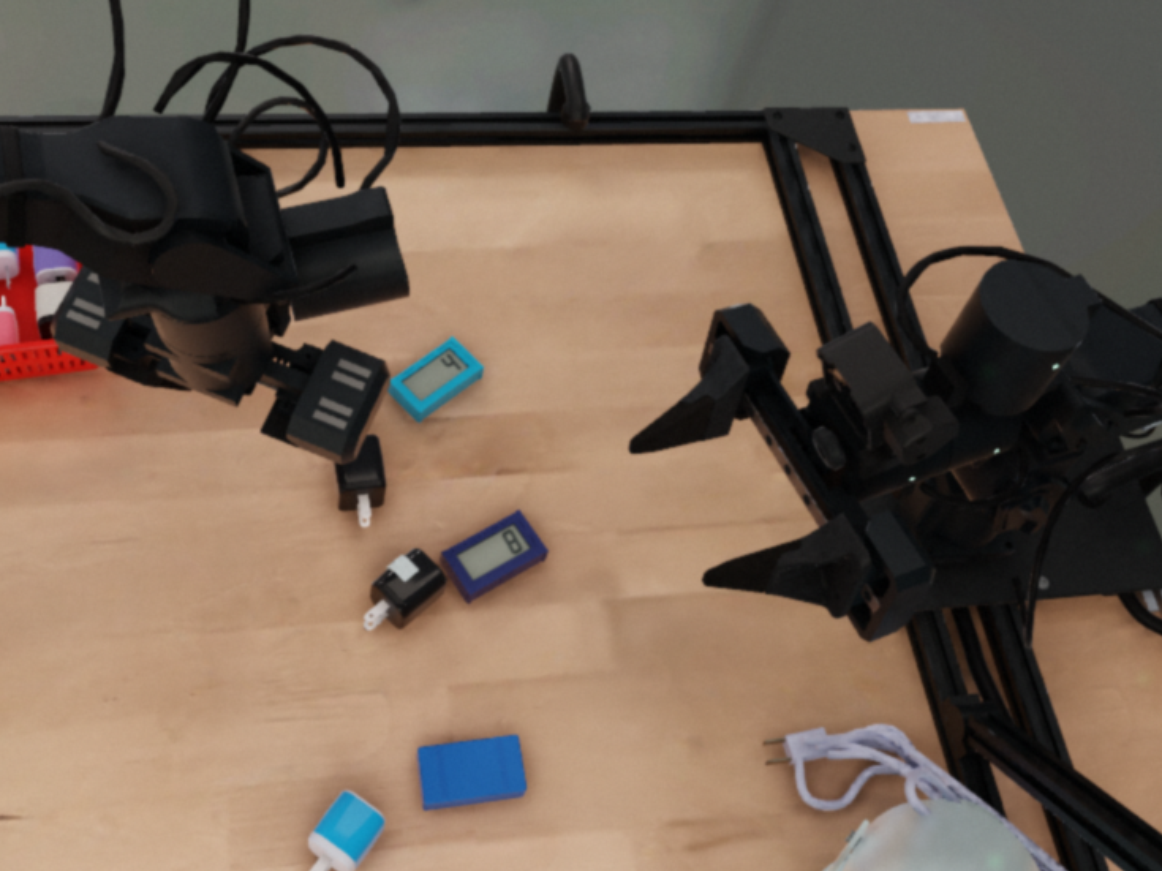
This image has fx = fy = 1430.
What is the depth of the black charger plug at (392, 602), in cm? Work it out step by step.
Physical size ≈ 5.8 cm
Opposite edges: (365, 630), (433, 562)
Size in pixels = √((433 − 365)² + (630 − 562)²) = 96 px
Depth = focal length × physical size / size in pixels = 1430 × 5.8 / 96 = 86.4 cm
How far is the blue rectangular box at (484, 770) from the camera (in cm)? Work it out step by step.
Physical size ≈ 6.1 cm
Opposite edges: (419, 779), (522, 765)
Size in pixels = √((522 − 419)² + (779 − 765)²) = 104 px
Depth = focal length × physical size / size in pixels = 1430 × 6.1 / 104 = 83.9 cm
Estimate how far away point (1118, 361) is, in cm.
79.2
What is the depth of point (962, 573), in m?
0.947
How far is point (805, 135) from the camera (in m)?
1.157
